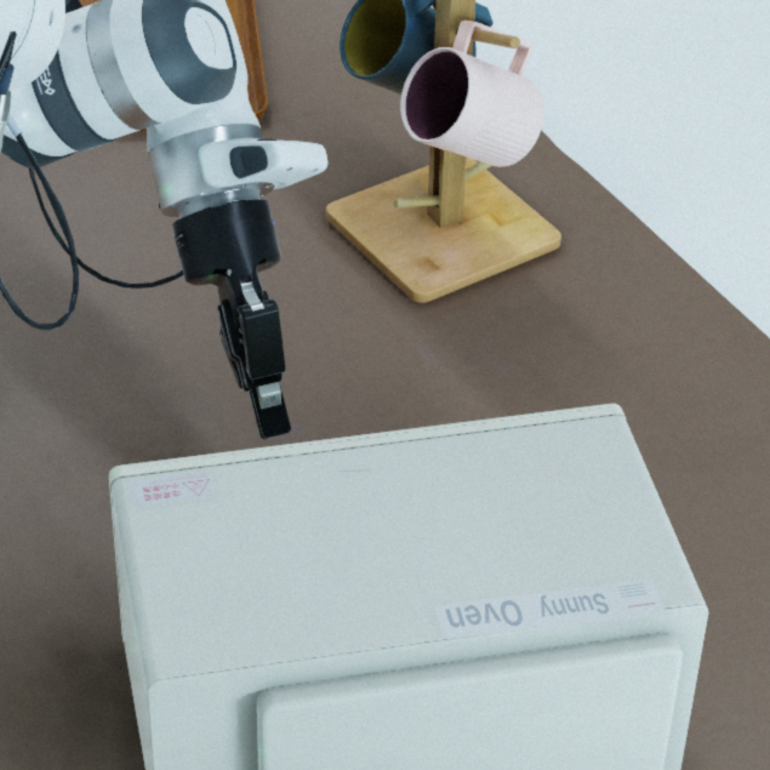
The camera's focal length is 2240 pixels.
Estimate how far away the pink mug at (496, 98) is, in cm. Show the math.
Real size: about 11.8 cm
Endpoints: (411, 69), (544, 114)
Size in pixels = sqrt((544 - 411)^2 + (114 - 69)^2) = 140 px
Depth = focal length * real size / size in pixels = 2240 * 11.8 / 140 = 188.8 cm
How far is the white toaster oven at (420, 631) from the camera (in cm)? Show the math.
Real size: about 36.3 cm
Endpoints: (128, 669), (703, 596)
Size in pixels = sqrt((703 - 128)^2 + (669 - 596)^2) = 580 px
Depth = focal length * real size / size in pixels = 2240 * 36.3 / 580 = 140.2 cm
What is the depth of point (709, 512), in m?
1.76
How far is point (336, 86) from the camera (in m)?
2.20
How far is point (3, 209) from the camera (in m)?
2.05
